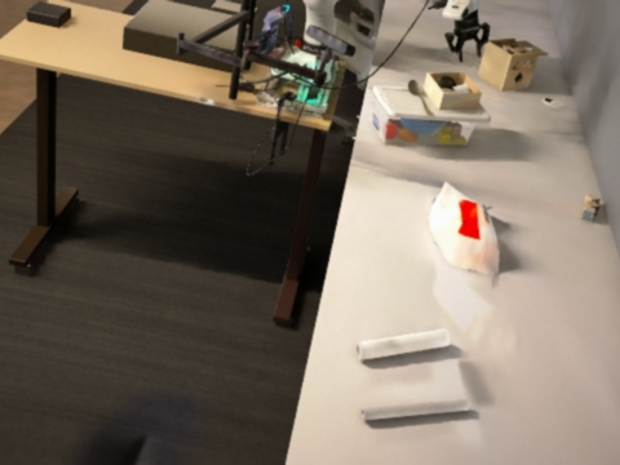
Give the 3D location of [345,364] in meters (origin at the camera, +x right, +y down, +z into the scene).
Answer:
(0.074, 0.276, 1.820)

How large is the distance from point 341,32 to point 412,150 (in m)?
1.723

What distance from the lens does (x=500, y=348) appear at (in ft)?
6.362

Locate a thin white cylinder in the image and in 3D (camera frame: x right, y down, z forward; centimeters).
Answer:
(430,408), at (23.9, 34.8, 171.8)

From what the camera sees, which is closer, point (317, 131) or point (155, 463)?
point (155, 463)

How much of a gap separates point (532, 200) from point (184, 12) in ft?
5.411

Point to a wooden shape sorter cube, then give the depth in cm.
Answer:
[503, 72], 315.7 cm

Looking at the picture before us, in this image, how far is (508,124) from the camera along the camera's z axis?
2.948 meters

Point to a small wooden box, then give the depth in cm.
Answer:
(452,100), 266.3 cm

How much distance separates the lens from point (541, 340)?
198.4cm

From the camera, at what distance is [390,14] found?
3.707 meters

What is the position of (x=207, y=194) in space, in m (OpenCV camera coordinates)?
(-0.504, -0.187, 4.307)

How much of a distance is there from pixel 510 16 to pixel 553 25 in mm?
195

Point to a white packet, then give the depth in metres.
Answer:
(464, 231), 2.200 metres

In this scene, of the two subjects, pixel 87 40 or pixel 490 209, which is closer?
pixel 490 209

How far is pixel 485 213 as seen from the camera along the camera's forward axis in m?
2.234

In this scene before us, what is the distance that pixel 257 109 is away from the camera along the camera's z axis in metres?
3.039

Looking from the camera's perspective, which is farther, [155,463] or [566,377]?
[155,463]

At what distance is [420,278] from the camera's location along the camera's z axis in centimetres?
211.9

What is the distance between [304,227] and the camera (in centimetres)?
356.8

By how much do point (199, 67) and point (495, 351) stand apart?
5.841 feet
